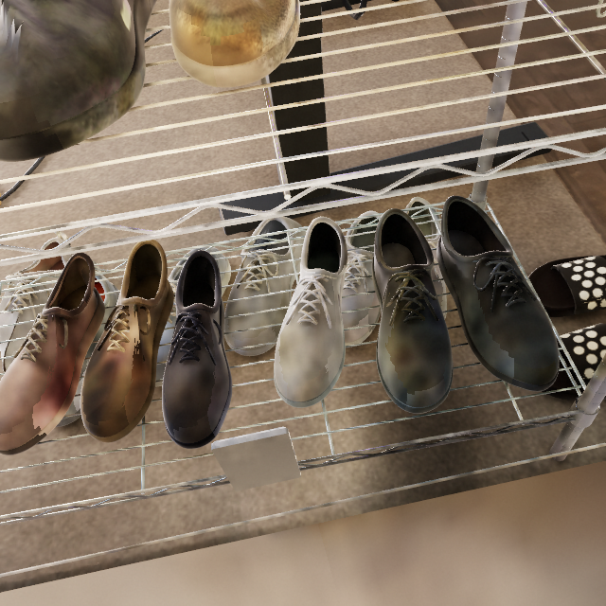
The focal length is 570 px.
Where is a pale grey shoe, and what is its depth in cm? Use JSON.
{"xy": [306, 328], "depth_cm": 73.2}
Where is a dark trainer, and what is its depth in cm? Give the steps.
Pixel: (493, 285)
Edge pixels: (443, 207), (540, 390)
Size in the image = sqrt((540 - 443)^2 + (390 - 207)^2) = 207 px
True size ≈ 27.7 cm
Depth = focal length * true size / size in the image = 570 * 27.7 / 207 = 76.3 cm
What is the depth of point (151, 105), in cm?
43.6
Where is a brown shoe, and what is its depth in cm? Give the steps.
Pixel: (66, 339)
Edge pixels: (23, 342), (80, 373)
Size in the image = sqrt((80 - 23)^2 + (373 - 342)^2) = 65 px
True size ≈ 8.7 cm
Depth = focal length * true size / size in the image = 570 * 8.7 / 65 = 76.3 cm
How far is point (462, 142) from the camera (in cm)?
118.4
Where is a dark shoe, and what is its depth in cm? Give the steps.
Pixel: (200, 334)
Edge pixels: (196, 251), (196, 447)
Size in the image = 447 - 251 = 196 px
True size ≈ 27.0 cm
Depth = focal length * true size / size in the image = 570 * 27.0 / 196 = 78.5 cm
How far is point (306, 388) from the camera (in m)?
0.715
